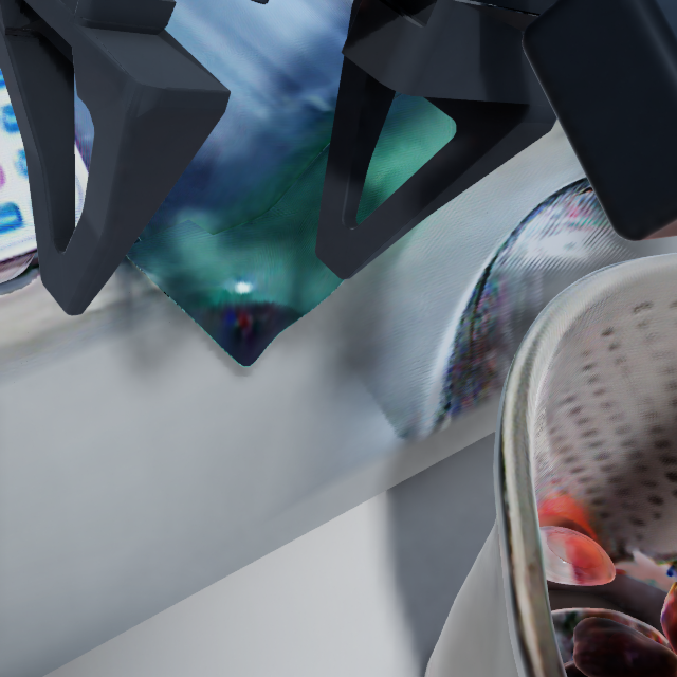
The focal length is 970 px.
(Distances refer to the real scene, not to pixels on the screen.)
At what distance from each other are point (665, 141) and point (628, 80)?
1.1 centimetres

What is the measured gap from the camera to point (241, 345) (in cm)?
45.3

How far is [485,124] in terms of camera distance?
0.25 meters

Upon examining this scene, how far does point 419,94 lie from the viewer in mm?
209

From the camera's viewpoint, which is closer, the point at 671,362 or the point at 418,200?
the point at 418,200

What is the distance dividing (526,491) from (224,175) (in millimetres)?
207

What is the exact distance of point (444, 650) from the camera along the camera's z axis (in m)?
0.70

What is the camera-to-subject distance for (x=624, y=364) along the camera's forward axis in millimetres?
597

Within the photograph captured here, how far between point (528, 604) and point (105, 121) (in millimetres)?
317

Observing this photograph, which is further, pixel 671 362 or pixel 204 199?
pixel 671 362

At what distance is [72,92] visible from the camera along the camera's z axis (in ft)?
0.69

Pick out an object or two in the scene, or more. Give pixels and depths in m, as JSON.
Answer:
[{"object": "green plastic wrapper", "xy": [234, 277], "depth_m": 0.438}]

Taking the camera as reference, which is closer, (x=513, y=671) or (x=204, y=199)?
(x=204, y=199)

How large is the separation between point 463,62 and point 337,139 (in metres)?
0.07

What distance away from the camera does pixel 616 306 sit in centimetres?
54.0

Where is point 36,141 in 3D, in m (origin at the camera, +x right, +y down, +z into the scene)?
(-0.065, -0.043, 0.208)

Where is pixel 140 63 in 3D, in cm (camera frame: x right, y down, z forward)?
(-3.4, -4.8, 16.7)

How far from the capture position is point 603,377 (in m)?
0.60
